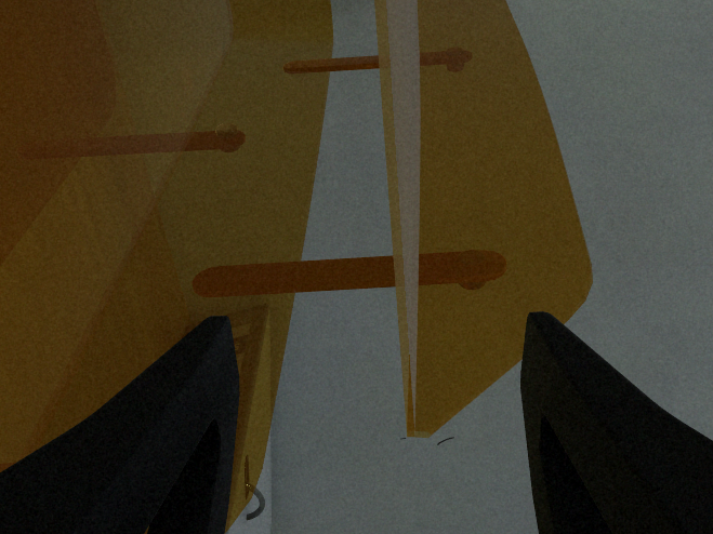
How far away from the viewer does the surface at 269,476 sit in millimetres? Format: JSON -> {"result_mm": 725}
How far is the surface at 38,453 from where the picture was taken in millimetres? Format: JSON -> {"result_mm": 74}
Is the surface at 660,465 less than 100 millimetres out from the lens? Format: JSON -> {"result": true}
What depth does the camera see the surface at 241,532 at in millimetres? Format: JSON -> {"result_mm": 527}
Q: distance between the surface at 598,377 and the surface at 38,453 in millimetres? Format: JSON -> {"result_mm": 57}
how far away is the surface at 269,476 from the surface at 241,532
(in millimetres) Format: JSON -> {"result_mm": 198}
